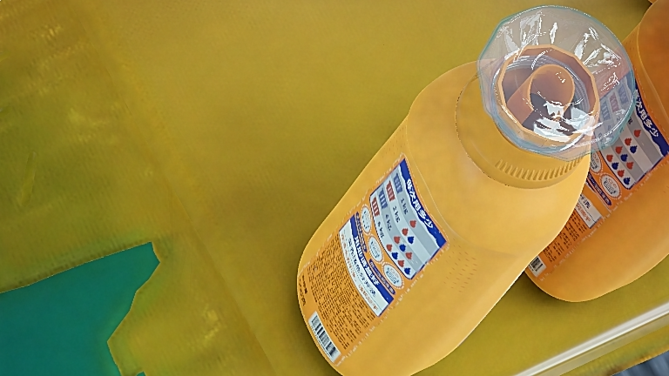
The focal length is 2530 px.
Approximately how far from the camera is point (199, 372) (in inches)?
48.38

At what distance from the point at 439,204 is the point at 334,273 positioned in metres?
0.15

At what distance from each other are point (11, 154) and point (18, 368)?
0.361 ft

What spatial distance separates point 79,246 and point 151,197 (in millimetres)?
46

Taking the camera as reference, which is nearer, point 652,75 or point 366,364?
point 652,75

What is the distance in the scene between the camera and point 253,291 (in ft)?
4.09

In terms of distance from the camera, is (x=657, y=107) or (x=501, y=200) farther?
(x=657, y=107)

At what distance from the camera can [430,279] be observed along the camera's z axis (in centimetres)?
111.0

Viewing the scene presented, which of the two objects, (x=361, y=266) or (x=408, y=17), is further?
(x=408, y=17)

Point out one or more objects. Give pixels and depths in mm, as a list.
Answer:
- orange bottle (455,177): 1036 mm

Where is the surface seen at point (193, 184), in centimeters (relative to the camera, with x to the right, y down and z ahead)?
(-7.0, -0.2, 126.0)

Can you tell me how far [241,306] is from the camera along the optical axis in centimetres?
124.6

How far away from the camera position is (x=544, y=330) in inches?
50.35

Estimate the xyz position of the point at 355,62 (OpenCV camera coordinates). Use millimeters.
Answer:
(11, -65, 1308)

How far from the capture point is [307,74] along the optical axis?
1.30 metres

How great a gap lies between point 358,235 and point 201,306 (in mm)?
123

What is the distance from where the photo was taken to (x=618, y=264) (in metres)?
1.22

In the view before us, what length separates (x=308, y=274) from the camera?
1219mm
